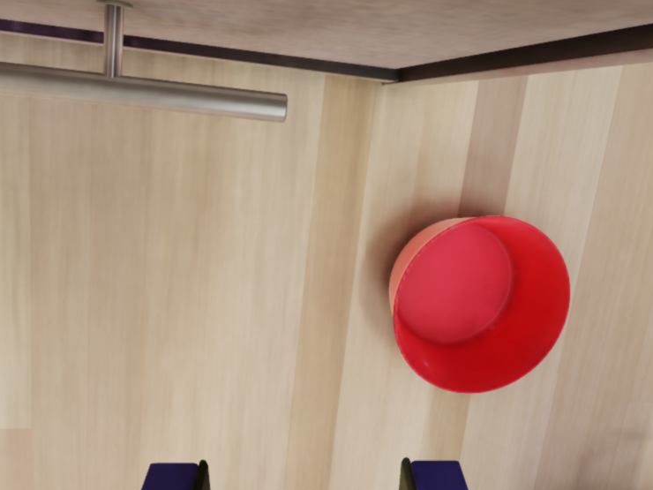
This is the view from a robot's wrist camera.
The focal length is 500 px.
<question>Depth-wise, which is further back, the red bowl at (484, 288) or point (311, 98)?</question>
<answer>The red bowl at (484, 288).</answer>
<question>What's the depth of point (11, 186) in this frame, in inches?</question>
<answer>11.4 inches.</answer>
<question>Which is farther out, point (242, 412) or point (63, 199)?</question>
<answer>Point (242, 412).</answer>
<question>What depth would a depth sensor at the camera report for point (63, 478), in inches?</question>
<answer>13.7 inches.</answer>
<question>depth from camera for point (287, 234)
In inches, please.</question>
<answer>13.0 inches.</answer>
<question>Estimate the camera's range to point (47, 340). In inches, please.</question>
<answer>12.6 inches.</answer>
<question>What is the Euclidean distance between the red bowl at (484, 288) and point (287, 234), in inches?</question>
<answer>5.9 inches.</answer>
